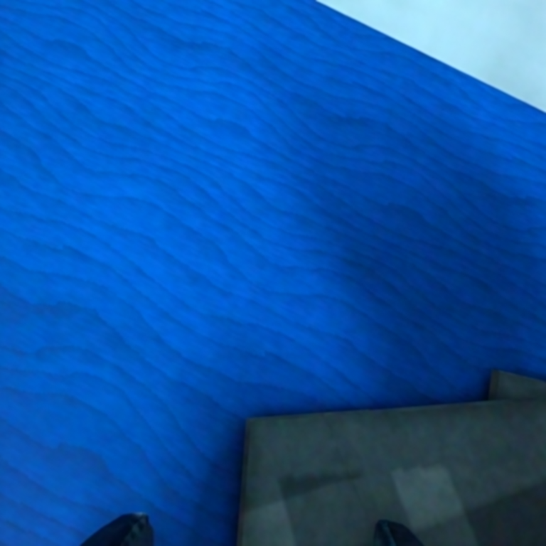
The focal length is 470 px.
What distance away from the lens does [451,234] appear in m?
0.153

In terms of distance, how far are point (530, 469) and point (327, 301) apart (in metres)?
0.065

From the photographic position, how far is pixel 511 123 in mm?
177

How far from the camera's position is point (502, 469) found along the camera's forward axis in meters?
0.115

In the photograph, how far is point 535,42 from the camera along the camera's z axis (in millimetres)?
251

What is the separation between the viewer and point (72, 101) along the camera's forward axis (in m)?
0.154

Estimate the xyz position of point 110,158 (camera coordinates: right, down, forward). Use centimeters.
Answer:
(-5.0, -3.5, 14.7)

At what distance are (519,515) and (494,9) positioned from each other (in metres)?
0.243

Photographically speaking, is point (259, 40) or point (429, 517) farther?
point (259, 40)

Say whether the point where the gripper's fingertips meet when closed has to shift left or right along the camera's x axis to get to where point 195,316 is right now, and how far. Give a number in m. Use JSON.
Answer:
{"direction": "left", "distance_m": 0.019}

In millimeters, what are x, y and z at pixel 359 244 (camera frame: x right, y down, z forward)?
(27, -9, 146)

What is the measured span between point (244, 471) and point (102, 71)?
135mm

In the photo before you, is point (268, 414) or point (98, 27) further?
point (98, 27)

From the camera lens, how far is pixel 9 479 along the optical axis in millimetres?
107

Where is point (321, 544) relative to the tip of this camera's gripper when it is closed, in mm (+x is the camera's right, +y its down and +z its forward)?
(13, 12, 24)

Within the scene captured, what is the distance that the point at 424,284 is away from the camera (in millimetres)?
143

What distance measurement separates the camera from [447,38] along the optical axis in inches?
10.61

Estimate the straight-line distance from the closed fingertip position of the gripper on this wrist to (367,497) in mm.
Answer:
37

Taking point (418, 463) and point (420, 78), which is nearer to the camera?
point (418, 463)

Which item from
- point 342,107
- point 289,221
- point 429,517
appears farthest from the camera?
point 342,107

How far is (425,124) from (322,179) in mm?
48

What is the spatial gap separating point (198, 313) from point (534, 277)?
4.14 inches

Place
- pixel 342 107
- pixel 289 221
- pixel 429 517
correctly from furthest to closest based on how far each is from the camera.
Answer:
pixel 342 107, pixel 289 221, pixel 429 517

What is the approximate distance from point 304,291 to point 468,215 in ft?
0.209

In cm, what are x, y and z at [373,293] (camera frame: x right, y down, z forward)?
(3.0, 0.6, 14.0)

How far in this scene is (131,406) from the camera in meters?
0.117
